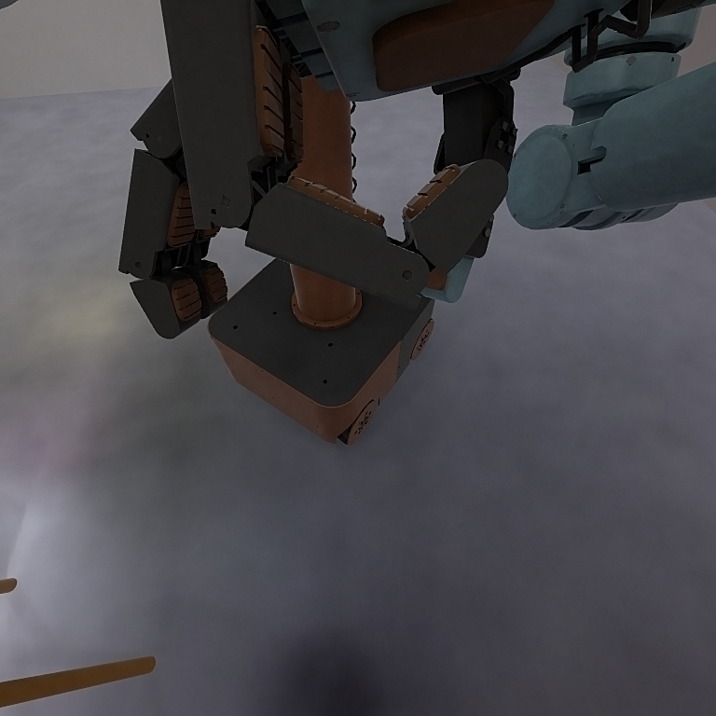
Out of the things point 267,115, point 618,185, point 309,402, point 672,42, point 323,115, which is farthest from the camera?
point 309,402

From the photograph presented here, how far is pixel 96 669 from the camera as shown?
724 mm

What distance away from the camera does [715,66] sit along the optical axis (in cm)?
18.8

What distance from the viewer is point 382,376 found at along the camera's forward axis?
1.010 meters

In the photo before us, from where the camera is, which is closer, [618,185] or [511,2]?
[511,2]

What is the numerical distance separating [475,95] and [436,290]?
87 mm

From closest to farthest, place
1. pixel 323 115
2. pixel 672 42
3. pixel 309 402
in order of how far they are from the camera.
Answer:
pixel 672 42 → pixel 323 115 → pixel 309 402

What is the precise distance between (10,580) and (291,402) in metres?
0.790

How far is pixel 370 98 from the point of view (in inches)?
6.37

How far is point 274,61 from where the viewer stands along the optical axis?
0.091 metres

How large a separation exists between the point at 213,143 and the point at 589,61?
0.117m

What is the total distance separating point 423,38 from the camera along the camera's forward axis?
0.098m

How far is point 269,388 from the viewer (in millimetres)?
1024

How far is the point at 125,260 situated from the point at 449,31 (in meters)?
0.133

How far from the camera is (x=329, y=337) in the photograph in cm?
100.2

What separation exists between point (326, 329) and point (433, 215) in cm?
92.9

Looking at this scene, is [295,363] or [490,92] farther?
[295,363]

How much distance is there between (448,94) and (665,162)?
0.124 m

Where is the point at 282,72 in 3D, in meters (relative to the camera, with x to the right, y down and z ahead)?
(-0.020, -0.076, 0.104)

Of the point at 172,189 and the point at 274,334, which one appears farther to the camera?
the point at 274,334

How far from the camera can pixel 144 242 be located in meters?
0.148

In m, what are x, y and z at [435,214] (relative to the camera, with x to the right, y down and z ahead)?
(0.018, -0.034, 0.092)

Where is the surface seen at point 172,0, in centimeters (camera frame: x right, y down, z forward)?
(-3.7, -7.1, 7.7)
